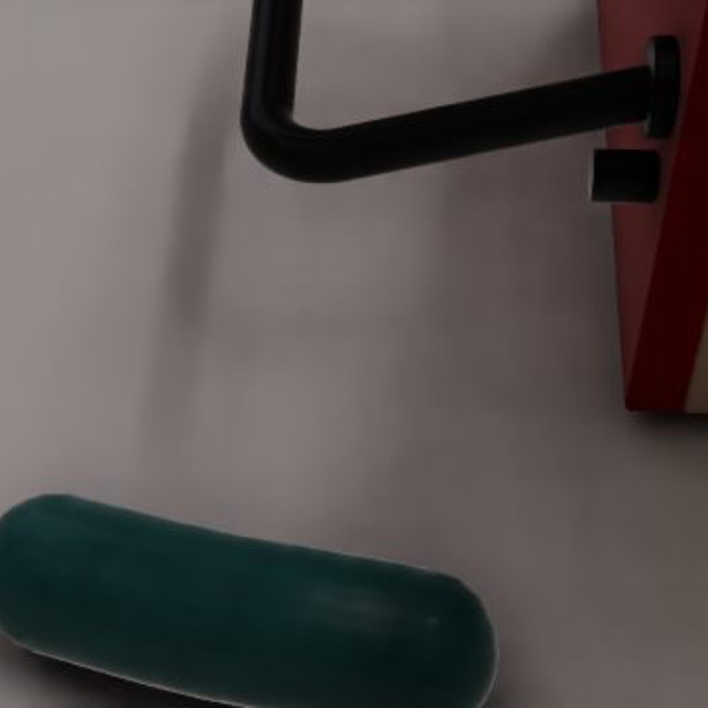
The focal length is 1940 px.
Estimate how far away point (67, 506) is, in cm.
27.9
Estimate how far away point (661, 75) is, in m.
0.267
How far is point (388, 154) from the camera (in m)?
0.278
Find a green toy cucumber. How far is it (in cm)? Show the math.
Position in the image: (209, 604)
Edges: (219, 701), (253, 537)
Size in pixels = √((253 - 219)² + (701 - 537)²) = 167 px
Actual size ≈ 2.3 cm
Distance from the camera = focal length · actual size / size in pixels = 1940 · 2.3 / 167 = 26.7 cm
